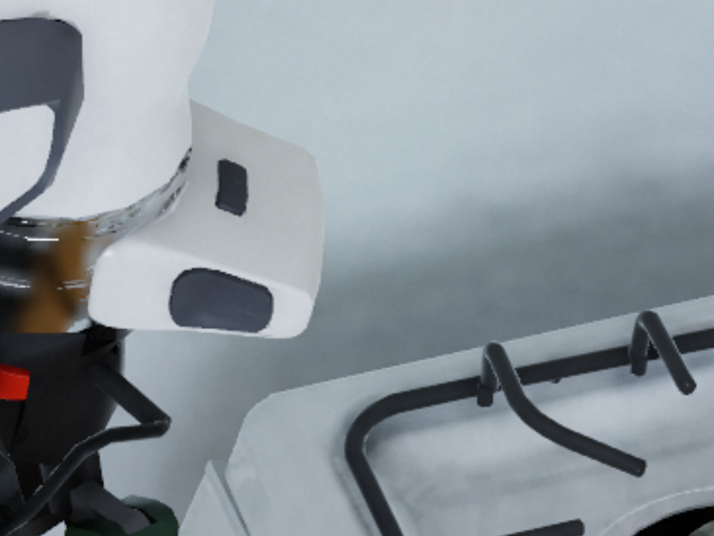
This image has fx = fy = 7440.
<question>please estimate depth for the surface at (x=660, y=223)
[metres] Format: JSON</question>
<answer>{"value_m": 2.76}</answer>
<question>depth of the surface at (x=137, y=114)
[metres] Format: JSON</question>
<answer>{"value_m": 2.11}</answer>
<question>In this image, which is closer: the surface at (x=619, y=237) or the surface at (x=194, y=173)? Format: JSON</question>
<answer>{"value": "surface at (x=194, y=173)"}</answer>
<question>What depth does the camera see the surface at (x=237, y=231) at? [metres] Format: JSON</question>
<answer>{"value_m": 2.16}</answer>
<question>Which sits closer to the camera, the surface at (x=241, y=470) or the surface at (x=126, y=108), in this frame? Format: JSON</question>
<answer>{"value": "surface at (x=126, y=108)"}</answer>
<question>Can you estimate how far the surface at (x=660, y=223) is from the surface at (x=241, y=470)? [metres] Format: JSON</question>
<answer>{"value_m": 0.23}</answer>
